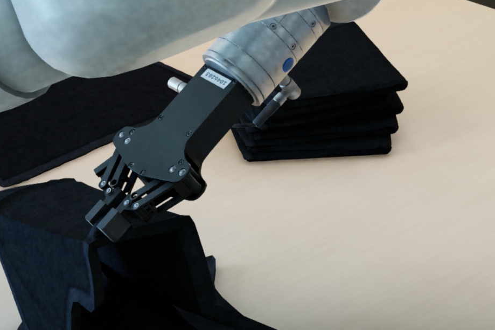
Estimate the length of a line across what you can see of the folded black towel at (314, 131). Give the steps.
True span ≈ 16.4 cm
Endpoints: (241, 138), (397, 125)
Apparent span = √((397 − 241)² + (138 − 125)²) = 157 px
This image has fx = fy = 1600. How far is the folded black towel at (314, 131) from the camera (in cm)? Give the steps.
Distance = focal length × true span ÷ apparent span = 1600 × 16.4 ÷ 157 = 167.1 cm
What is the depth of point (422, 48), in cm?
190.4
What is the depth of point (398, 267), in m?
1.455
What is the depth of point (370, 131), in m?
1.670
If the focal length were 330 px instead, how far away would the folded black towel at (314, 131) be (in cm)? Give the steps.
Distance = focal length × true span ÷ apparent span = 330 × 16.4 ÷ 157 = 34.5 cm
